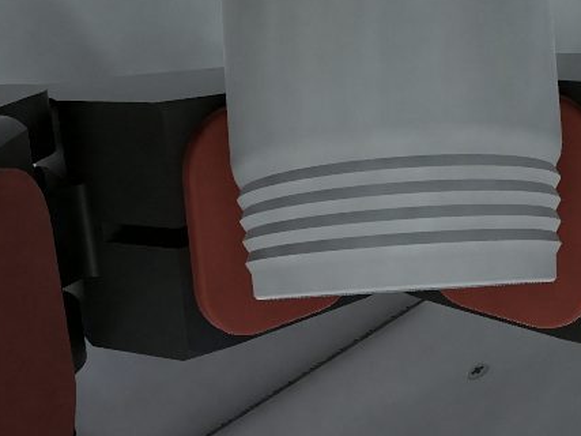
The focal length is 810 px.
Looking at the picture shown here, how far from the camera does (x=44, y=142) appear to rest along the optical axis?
11.2cm

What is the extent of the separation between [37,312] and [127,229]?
35mm

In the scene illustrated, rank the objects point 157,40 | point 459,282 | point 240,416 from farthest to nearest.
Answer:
point 240,416
point 157,40
point 459,282

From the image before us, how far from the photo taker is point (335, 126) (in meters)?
0.08

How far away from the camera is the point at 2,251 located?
0.08 m

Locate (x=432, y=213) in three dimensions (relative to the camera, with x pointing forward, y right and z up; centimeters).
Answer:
(7.9, 1.4, 0.0)

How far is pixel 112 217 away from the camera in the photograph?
11.7cm

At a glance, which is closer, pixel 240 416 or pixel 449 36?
pixel 449 36

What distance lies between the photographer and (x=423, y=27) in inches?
3.14

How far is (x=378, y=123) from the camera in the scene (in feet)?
0.26

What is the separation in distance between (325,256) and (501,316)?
5.0 cm

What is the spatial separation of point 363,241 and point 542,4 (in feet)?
0.11

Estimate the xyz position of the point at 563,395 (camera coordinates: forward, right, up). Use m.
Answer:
(0.224, 0.077, -0.050)

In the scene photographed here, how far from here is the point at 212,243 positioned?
11.4cm

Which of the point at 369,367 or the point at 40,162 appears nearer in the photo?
the point at 40,162

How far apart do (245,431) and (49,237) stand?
253 millimetres

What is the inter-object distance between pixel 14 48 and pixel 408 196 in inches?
10.15

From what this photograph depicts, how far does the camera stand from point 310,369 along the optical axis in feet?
1.11

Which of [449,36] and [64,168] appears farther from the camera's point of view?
[64,168]

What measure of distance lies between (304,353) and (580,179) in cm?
24.1

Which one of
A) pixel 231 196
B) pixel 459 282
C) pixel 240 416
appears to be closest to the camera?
pixel 459 282

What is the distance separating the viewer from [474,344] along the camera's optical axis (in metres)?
0.28

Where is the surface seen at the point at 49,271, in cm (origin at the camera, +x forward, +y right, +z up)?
(9.0, -2.6, -0.6)
